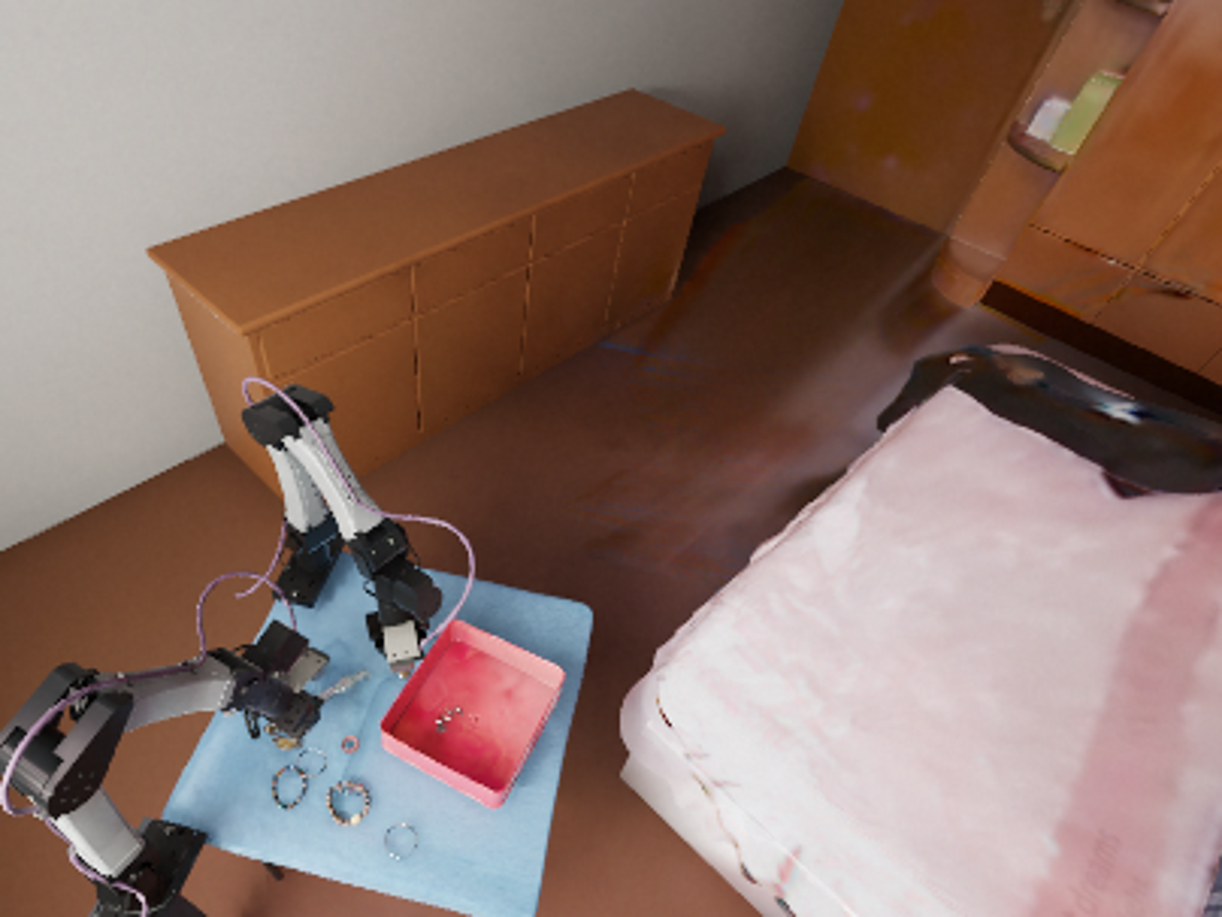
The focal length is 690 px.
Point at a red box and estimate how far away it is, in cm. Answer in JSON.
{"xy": [470, 764], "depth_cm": 116.9}
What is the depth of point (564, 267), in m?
2.331
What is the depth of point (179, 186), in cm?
173.8
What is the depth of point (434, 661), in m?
1.269
